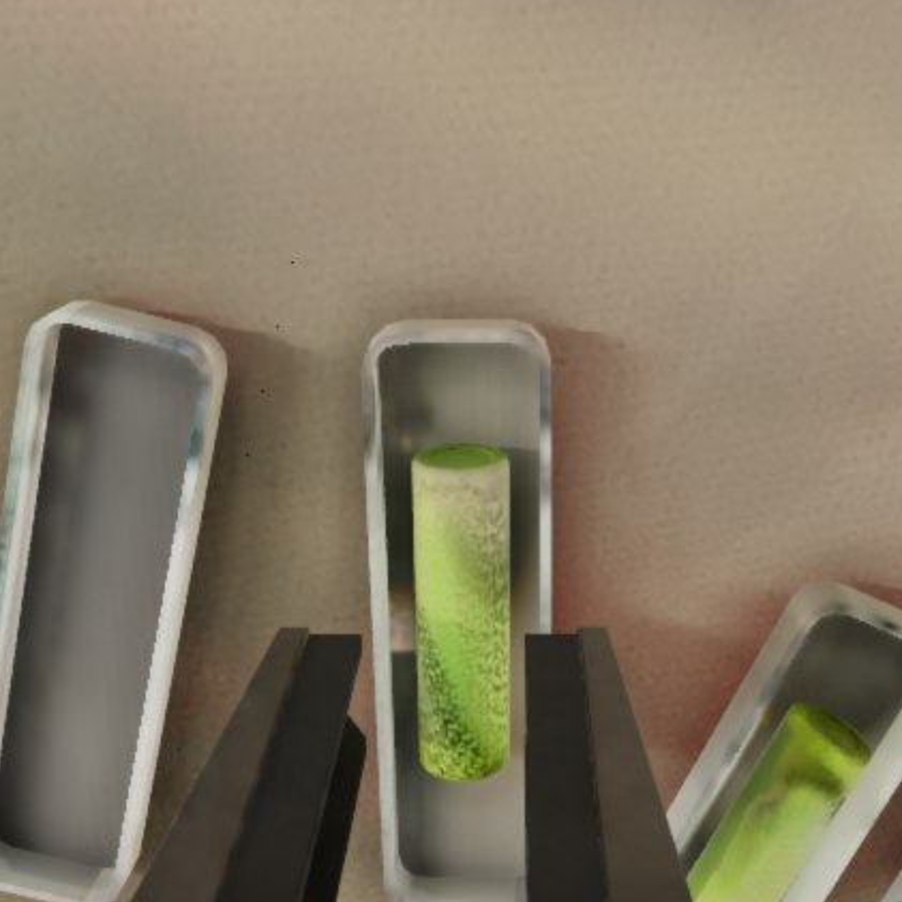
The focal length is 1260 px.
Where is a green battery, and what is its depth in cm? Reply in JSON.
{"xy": [478, 585], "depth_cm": 18.9}
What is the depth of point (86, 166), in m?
0.189
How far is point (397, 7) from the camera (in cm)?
18.2
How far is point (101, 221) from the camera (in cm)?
19.2
